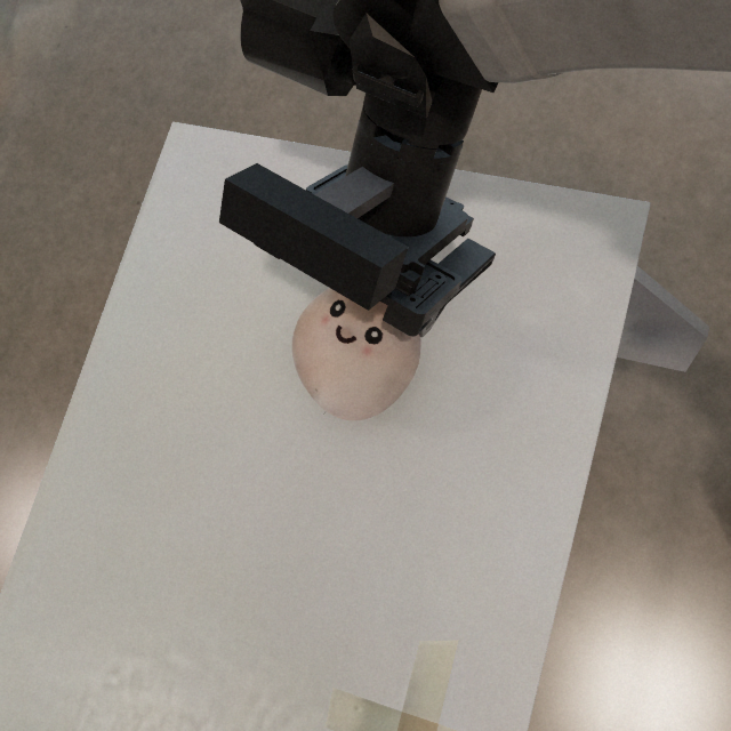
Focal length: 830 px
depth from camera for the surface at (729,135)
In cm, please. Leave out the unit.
136
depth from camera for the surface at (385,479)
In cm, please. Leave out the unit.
58
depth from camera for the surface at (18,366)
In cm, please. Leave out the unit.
153
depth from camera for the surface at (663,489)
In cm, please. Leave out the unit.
124
